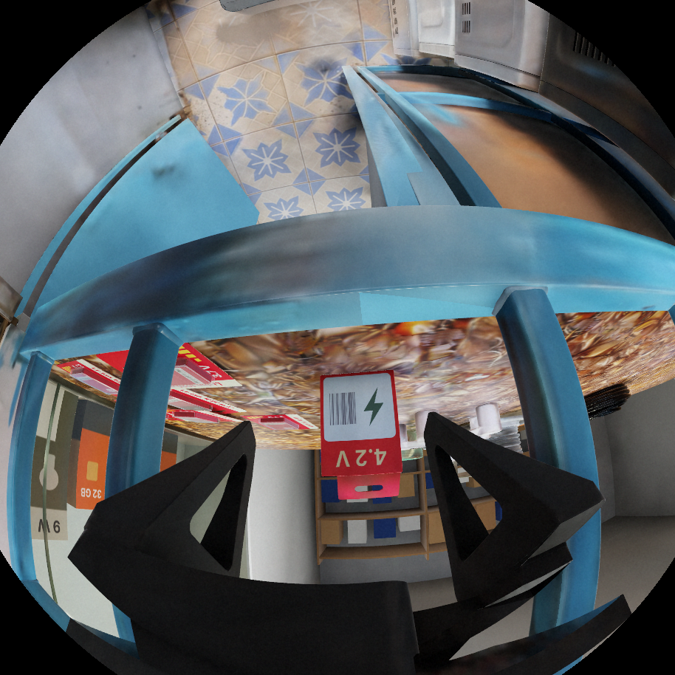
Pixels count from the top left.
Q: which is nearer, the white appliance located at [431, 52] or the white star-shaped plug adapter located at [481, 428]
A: the white star-shaped plug adapter
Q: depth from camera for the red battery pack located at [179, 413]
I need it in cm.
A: 27.8 cm
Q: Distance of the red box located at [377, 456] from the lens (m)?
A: 0.170 m
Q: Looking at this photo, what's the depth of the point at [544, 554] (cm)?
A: 3.9 cm
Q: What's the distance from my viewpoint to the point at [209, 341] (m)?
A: 0.152 m
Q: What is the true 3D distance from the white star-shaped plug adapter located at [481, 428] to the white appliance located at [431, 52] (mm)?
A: 835 mm
